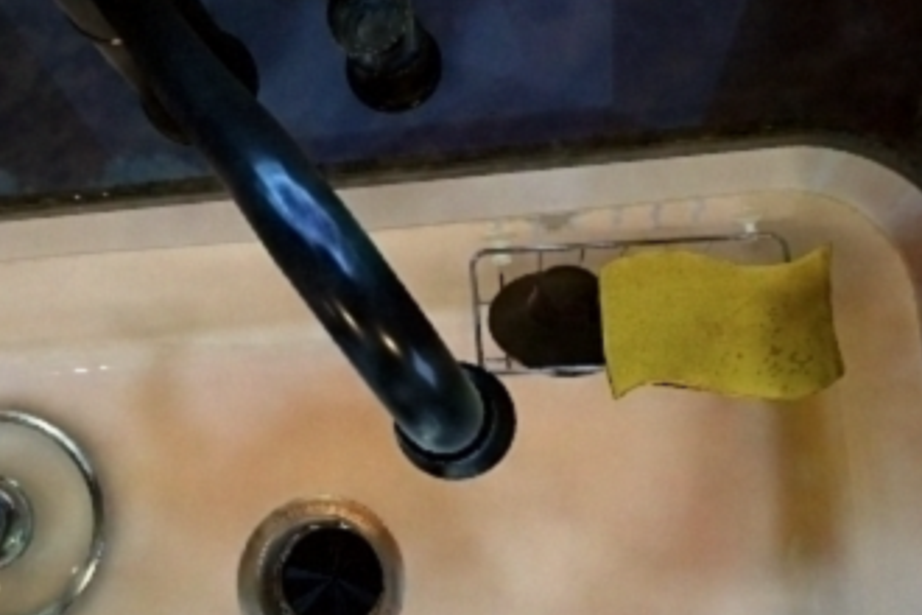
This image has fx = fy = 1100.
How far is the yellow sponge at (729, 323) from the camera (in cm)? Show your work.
Actual size ≈ 11.5 cm
Endpoints: (604, 330), (832, 319)
Size in the image = √((832 − 604)² + (330 − 319)²) = 228 px
Depth = focal length × actual size / size in the image = 1100 × 11.5 / 228 = 55.5 cm
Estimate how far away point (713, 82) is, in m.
0.524
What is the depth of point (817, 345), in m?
0.557
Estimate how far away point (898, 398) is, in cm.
58.6
